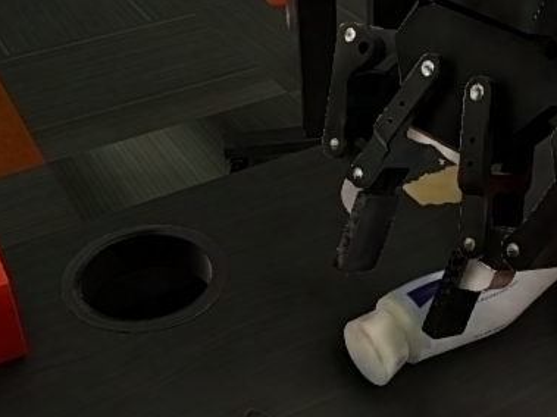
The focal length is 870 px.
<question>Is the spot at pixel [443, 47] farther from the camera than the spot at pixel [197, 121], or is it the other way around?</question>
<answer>spot at pixel [197, 121]</answer>
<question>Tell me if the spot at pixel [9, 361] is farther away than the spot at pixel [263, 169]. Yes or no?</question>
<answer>no</answer>
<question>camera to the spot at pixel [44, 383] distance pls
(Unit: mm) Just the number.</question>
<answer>400</answer>
